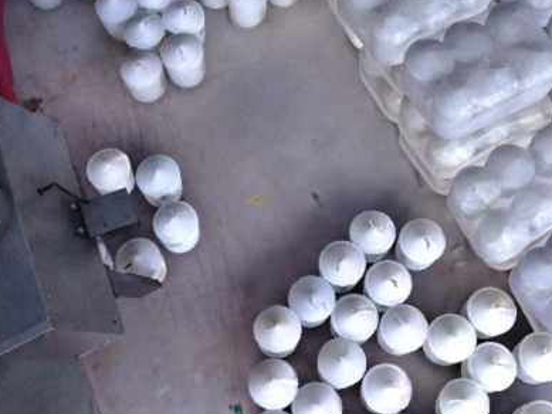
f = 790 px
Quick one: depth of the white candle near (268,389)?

Around 60.1 centimetres

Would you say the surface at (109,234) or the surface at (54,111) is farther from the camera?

The surface at (54,111)

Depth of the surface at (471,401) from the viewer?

Around 60.1 centimetres

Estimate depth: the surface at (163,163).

Around 67.2 centimetres

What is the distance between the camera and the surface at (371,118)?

Around 72.9 centimetres

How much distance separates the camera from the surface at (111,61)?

Around 75.3 centimetres

